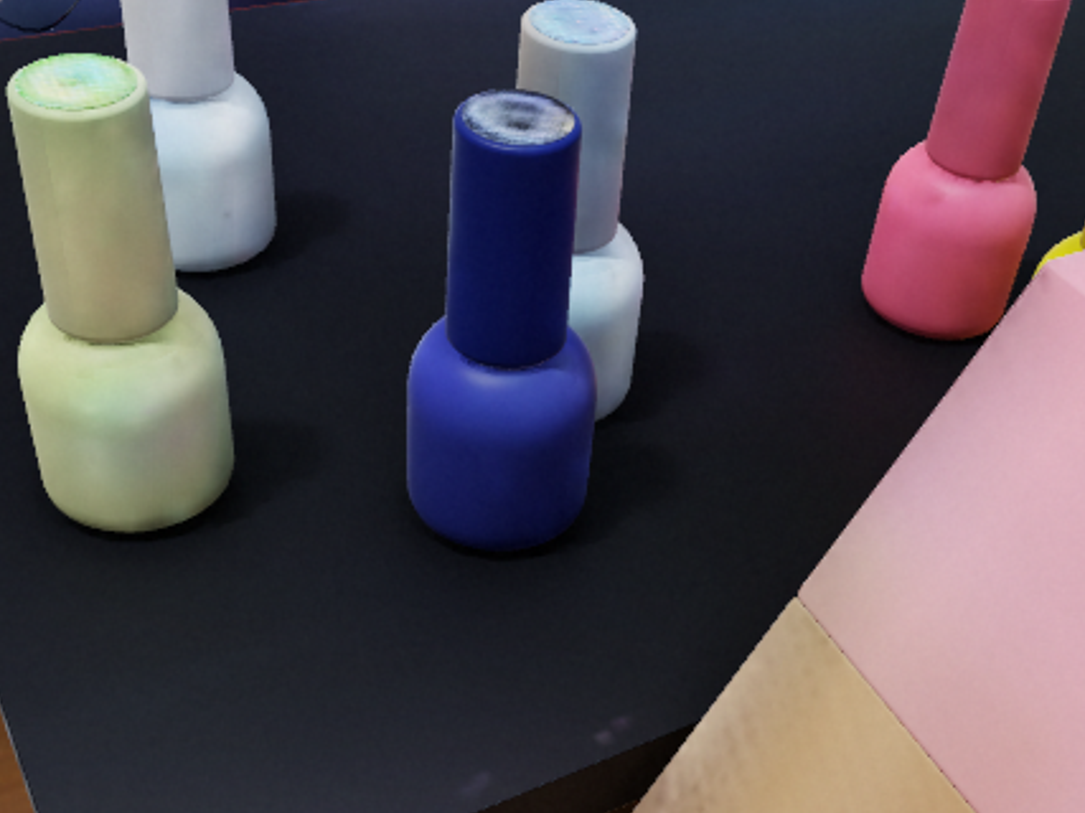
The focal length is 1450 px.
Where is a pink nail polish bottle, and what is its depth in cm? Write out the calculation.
Location: (949, 260)
Edges: (924, 335), (965, 179)
Size in pixels = √((965 − 924)² + (335 − 179)²) = 161 px
Physical size ≈ 3.4 cm
Depth = focal length × physical size / size in pixels = 1450 × 3.4 / 161 = 30.6 cm
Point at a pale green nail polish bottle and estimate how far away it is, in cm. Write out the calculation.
Location: (128, 415)
Edges: (30, 423), (228, 403)
Size in pixels = √((228 − 30)² + (423 − 403)²) = 199 px
Physical size ≈ 3.0 cm
Depth = focal length × physical size / size in pixels = 1450 × 3.0 / 199 = 21.9 cm
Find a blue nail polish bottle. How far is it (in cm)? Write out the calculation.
Location: (512, 483)
Edges: (406, 430), (591, 442)
Size in pixels = √((591 − 406)² + (442 − 430)²) = 185 px
Physical size ≈ 3.1 cm
Depth = focal length × physical size / size in pixels = 1450 × 3.1 / 185 = 24.3 cm
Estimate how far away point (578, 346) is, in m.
0.238
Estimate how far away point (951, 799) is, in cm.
18.9
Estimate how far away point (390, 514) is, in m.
0.254
